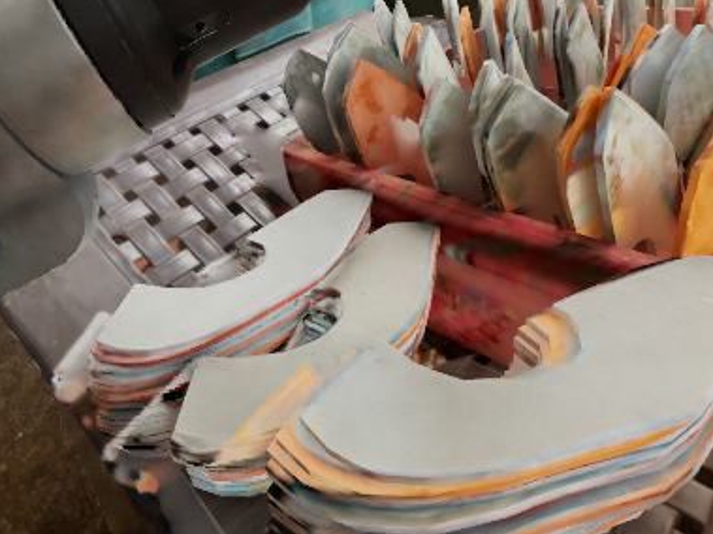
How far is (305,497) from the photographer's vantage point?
0.18 meters

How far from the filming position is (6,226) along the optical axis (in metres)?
0.14

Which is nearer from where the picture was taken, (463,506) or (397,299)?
(463,506)

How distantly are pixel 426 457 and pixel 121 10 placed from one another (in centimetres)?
15.6

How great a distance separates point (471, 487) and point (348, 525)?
0.134 feet

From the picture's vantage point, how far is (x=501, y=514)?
17.5 cm

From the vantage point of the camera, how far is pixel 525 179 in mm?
293

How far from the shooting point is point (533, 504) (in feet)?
0.59

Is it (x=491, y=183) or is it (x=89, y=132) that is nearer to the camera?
(x=89, y=132)

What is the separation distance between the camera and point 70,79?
0.12 meters

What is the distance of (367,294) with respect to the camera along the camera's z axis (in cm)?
28.5

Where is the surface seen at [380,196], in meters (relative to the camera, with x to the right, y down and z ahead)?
(0.015, -0.049, 0.347)

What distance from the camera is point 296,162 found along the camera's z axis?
0.39 meters

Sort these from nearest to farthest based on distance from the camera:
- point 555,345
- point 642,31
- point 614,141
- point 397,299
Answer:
point 555,345
point 614,141
point 397,299
point 642,31

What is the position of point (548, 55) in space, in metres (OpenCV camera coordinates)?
(0.186, -0.210, 0.509)

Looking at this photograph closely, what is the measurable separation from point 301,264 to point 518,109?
0.14 metres

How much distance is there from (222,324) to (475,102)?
0.568 feet
